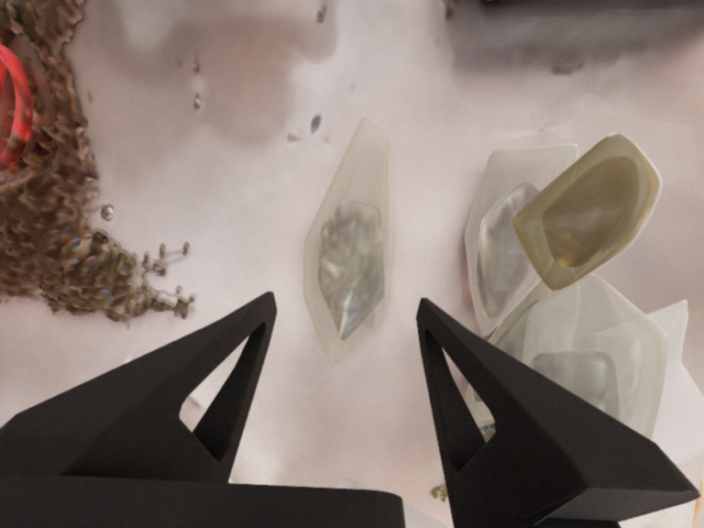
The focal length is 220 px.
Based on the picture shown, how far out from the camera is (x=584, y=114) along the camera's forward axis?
16.9 centimetres

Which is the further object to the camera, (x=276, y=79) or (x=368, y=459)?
(x=368, y=459)

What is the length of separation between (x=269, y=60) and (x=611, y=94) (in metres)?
0.26

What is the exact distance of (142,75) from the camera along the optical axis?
0.558ft

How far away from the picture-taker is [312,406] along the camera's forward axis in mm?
187

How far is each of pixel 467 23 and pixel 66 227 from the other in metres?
0.34

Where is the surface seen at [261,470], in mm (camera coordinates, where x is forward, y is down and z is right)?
(191, 177, -77)

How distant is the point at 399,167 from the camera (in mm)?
173

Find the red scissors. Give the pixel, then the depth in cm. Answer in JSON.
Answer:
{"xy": [10, 154], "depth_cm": 15.8}

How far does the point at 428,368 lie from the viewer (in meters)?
0.10

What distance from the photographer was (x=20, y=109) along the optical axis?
156 mm

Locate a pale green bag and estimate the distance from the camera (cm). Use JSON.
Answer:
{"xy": [350, 274], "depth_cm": 14.7}

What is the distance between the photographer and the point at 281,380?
0.18 metres

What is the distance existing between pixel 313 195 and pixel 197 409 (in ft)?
0.67

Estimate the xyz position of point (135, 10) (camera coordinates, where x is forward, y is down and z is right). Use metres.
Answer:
(0.167, -0.190, -0.162)

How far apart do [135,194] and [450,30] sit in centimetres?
27.2

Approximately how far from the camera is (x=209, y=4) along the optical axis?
166 millimetres
